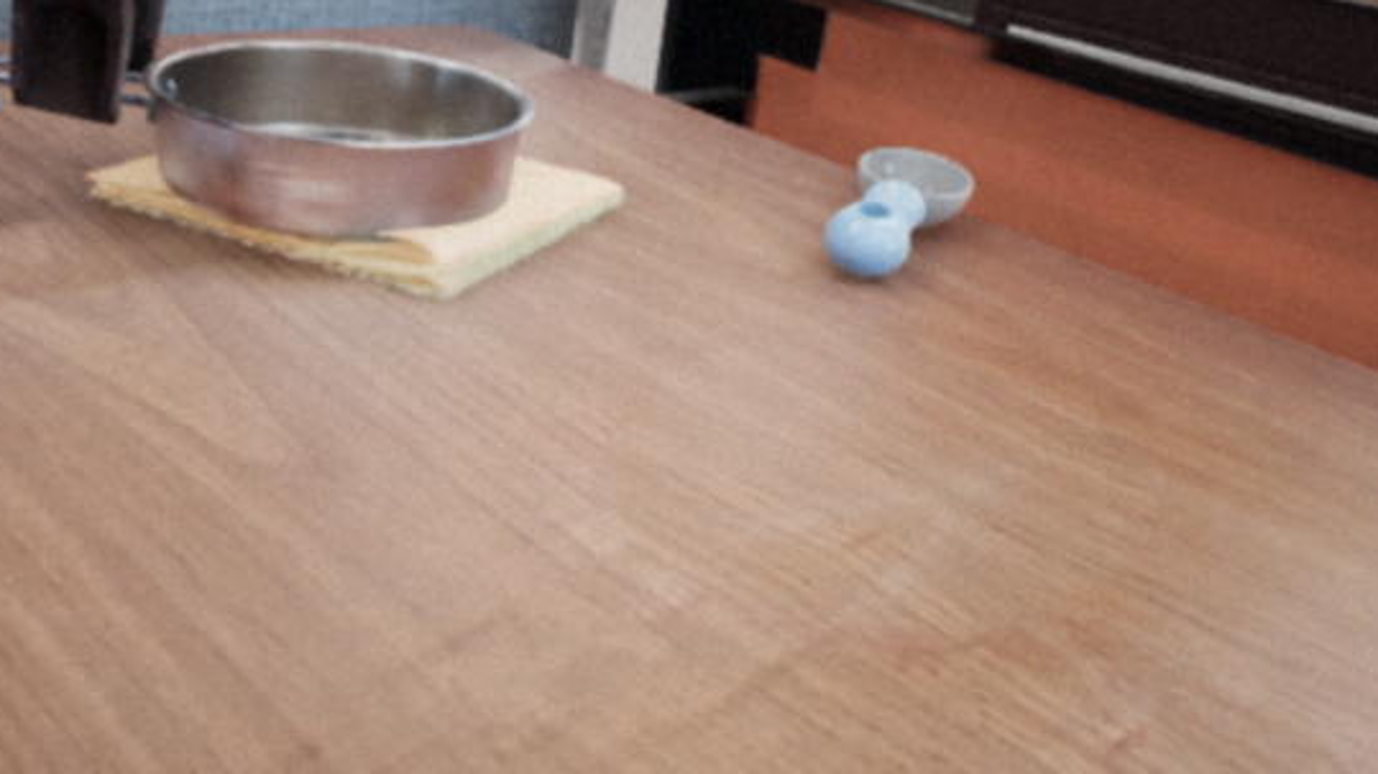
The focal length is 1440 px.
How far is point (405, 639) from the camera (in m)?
0.218
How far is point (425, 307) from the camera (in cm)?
33.5
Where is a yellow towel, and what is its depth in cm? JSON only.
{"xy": [464, 259], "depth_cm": 35.5}
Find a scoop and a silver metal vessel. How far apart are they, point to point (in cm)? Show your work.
Scoop: at (873, 223), depth ≈ 39.3 cm
Silver metal vessel: at (374, 164), depth ≈ 33.9 cm
Offset across the image ≈ 12.3 cm
Depth offset = 39.3 - 33.9 = 5.4 cm
Distance = √(offset across the image² + depth offset²) = √(12.3² + 5.4²) = 13.4 cm
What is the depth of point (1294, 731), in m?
0.233
